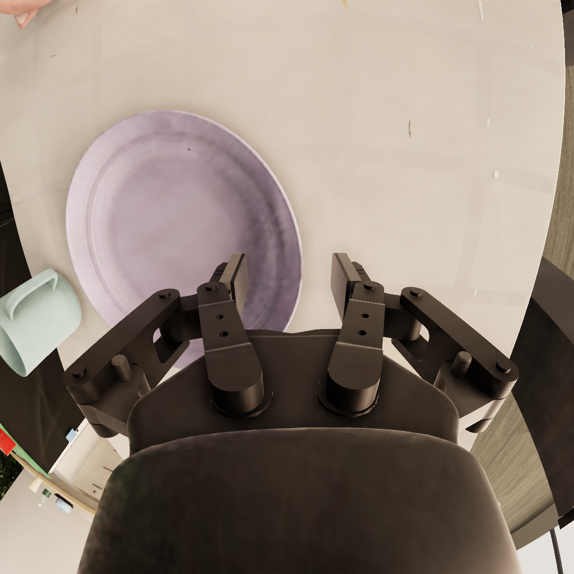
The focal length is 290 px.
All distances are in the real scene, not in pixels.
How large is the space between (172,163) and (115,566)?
0.200 m

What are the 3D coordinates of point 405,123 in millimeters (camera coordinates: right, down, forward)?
(69, -95, 141)

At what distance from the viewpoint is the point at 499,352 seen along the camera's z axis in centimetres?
7.3

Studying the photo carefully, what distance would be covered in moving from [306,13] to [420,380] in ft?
0.636

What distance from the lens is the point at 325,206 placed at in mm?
174

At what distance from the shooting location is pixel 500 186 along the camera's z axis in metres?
0.143

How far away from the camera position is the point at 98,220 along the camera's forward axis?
197mm

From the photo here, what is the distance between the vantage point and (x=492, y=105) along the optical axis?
4.79 inches

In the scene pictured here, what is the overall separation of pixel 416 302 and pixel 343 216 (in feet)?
0.293

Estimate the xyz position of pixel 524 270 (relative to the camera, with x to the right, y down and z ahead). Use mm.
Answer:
(172, -12, 162)

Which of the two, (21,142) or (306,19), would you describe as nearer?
(306,19)

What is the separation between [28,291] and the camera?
18.1cm

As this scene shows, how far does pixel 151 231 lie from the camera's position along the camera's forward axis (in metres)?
0.199

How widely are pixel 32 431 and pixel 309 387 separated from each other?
2.966ft

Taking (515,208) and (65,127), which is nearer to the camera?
(515,208)

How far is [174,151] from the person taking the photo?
0.165 metres

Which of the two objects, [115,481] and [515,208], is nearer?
[115,481]
